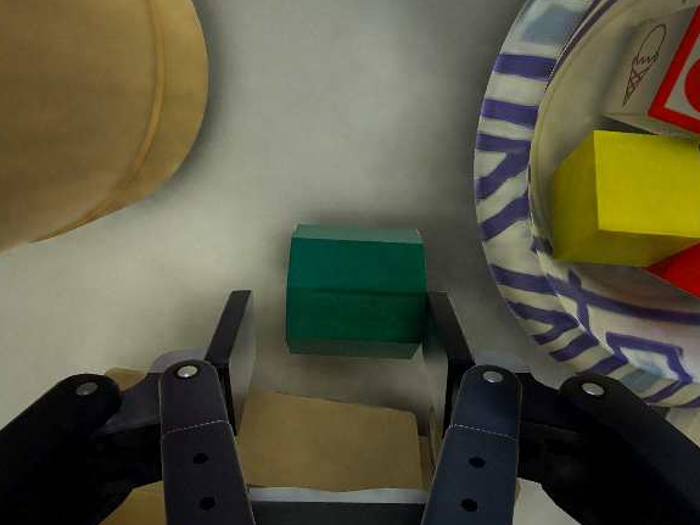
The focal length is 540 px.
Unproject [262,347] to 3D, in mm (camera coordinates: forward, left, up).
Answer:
(197, 32, -31)

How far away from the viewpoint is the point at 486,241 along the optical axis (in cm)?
15.0

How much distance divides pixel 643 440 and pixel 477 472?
0.108 ft

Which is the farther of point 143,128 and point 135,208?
point 135,208

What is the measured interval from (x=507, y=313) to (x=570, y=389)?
0.09m

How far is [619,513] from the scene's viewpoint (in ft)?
0.35

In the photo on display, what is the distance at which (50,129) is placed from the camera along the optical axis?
84 mm

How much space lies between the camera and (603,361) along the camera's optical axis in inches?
6.17

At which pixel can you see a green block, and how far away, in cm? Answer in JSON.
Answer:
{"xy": [326, 281], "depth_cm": 15.1}

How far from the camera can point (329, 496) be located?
8.7cm

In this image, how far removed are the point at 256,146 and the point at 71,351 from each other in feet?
0.34

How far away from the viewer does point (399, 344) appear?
156 millimetres

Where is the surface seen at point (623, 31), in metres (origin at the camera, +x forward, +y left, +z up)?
(0.166, -0.082, 0.070)

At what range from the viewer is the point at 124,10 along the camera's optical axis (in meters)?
0.11

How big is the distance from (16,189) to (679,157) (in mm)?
156

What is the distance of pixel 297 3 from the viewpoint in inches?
6.49

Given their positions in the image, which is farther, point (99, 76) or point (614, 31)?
point (614, 31)

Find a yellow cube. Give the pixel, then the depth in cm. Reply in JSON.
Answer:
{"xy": [603, 201], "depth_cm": 14.4}
